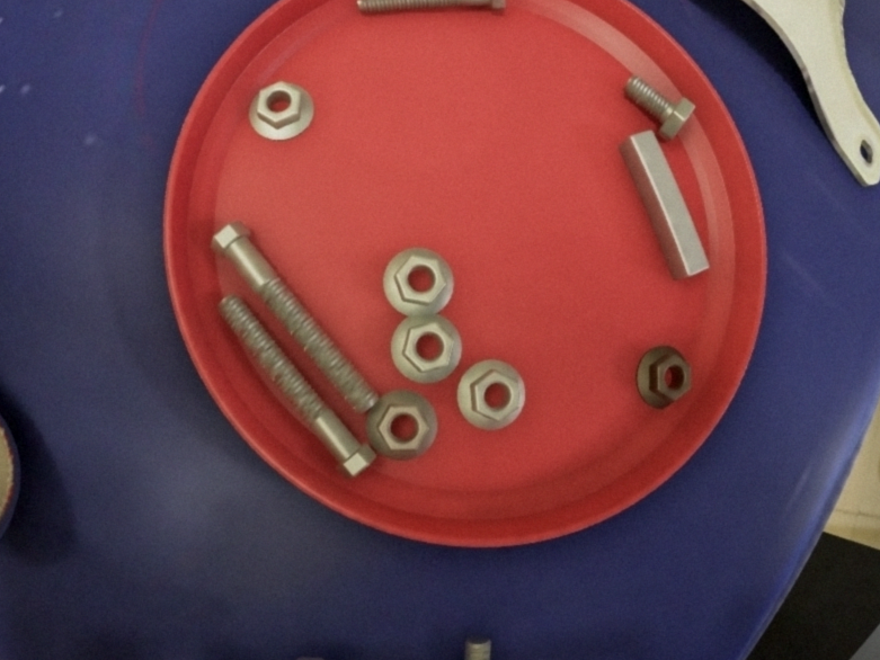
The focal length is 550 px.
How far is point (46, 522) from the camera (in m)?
0.108
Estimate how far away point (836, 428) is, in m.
0.110
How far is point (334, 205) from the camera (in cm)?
11.0
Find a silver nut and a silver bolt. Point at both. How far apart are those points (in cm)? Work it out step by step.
Silver nut: pixel (411, 364), depth ≈ 10.5 cm
Silver bolt: pixel (280, 373), depth ≈ 10.2 cm
Difference in the image plane ≈ 2.5 cm
Depth difference = 10.5 − 10.2 = 0.3 cm
Total distance = √(difference in the image plane² + depth difference²) = √(2.5² + 0.3²) = 2.5 cm
